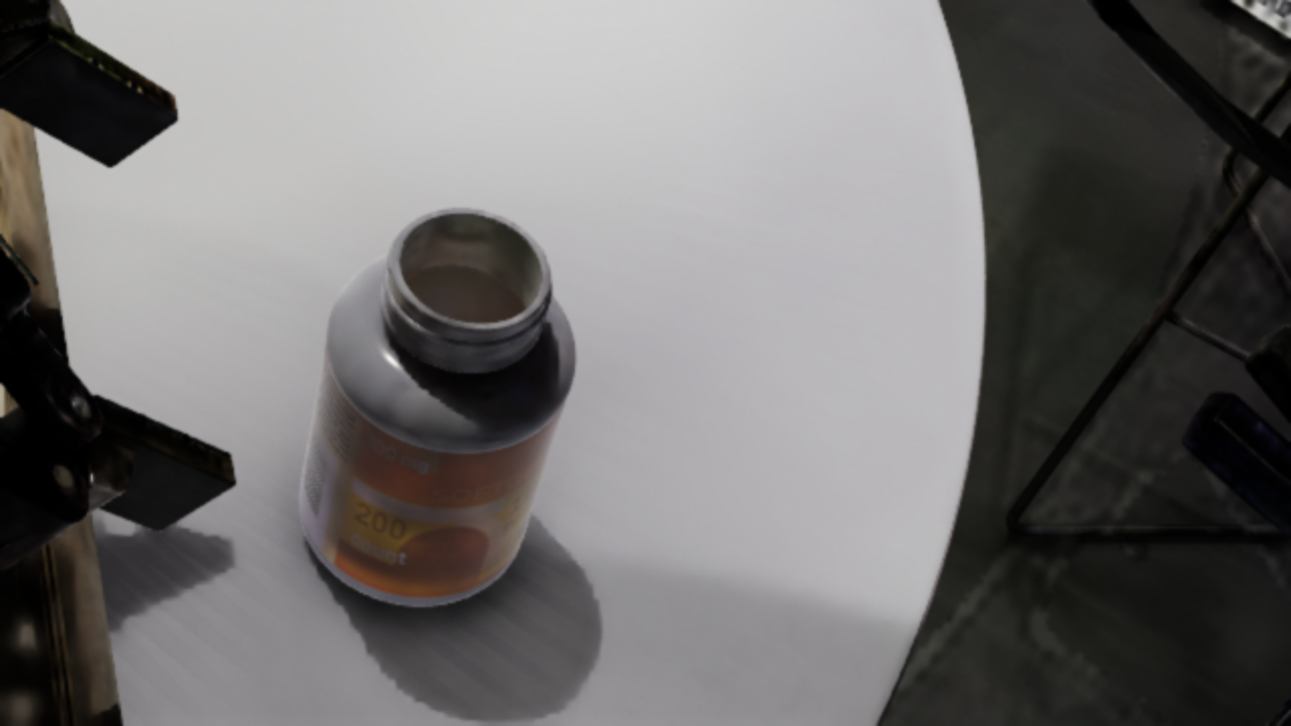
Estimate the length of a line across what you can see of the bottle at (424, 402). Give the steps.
True size ≈ 5.4 cm
Opposite edges: (321, 370), (552, 443)
Size in the image = √((552 - 321)² + (443 - 370)²) = 242 px
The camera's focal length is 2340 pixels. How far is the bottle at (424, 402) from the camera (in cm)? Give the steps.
Depth = focal length × true size / size in the image = 2340 × 5.4 / 242 = 52.2 cm
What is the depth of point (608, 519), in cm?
59.1
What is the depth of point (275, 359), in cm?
59.9
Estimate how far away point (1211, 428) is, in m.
0.800
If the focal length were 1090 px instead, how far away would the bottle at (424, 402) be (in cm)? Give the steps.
Depth = focal length × true size / size in the image = 1090 × 5.4 / 242 = 24.3 cm
